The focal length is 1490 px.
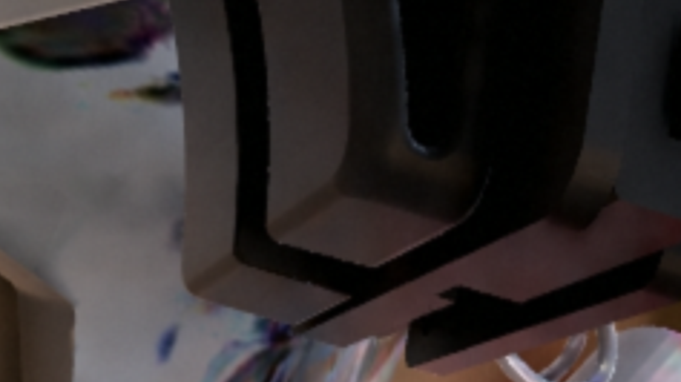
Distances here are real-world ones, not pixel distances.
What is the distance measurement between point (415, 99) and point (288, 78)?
11mm

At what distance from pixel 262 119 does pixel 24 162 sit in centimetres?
6.0

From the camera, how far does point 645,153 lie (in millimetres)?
100

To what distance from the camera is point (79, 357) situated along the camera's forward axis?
0.626ft

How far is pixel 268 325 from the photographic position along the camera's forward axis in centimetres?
20.9

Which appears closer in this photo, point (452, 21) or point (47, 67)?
point (452, 21)

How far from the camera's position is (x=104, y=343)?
19.3 cm

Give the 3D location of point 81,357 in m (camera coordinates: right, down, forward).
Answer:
(-0.033, 0.021, 0.191)

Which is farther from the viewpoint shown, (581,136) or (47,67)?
(47,67)

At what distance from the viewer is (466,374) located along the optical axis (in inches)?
10.51

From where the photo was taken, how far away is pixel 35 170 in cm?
18.5

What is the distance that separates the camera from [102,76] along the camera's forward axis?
193 millimetres

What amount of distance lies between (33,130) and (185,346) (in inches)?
1.44

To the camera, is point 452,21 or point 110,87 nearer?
point 452,21

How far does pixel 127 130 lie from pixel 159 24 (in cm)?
1.7

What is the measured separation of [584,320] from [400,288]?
0.051 ft

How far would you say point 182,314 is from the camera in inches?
7.84

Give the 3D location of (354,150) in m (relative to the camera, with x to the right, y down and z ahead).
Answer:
(0.001, -0.003, 0.105)

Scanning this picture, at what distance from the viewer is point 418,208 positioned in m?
0.11

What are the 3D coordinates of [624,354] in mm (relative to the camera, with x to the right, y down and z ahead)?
(50, 29, 263)
